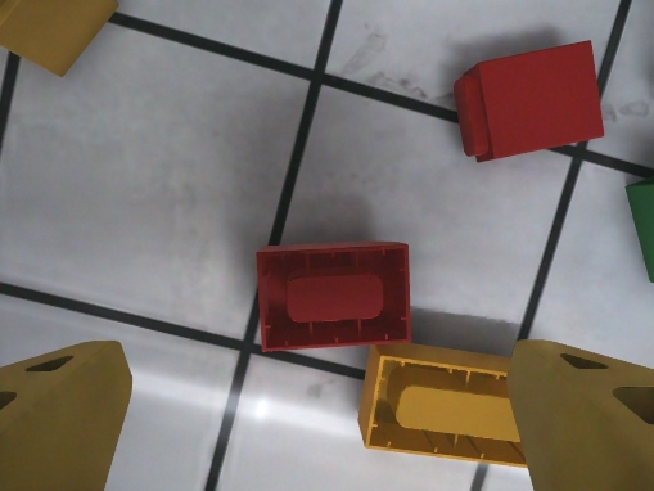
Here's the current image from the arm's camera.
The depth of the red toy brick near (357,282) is 14.8 cm.
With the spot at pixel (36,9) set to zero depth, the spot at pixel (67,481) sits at -5.3 cm.
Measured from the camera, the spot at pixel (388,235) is 17.2 cm away.
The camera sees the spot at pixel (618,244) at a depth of 17.7 cm.
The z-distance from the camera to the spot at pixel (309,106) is 16.5 cm.
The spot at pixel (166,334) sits 17.0 cm from the camera.
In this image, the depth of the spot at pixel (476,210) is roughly 17.3 cm.
